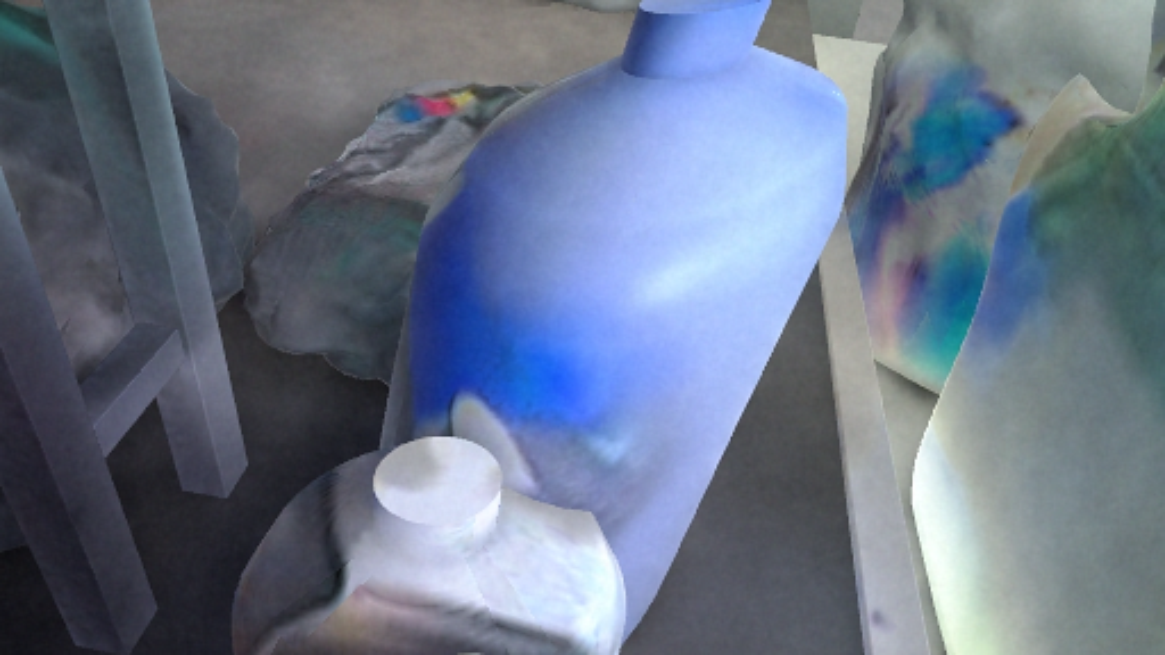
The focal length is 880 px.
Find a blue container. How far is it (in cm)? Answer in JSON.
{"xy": [672, 260], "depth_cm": 39.9}
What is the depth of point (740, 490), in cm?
78.4
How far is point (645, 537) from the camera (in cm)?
52.4
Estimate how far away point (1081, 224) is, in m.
0.603
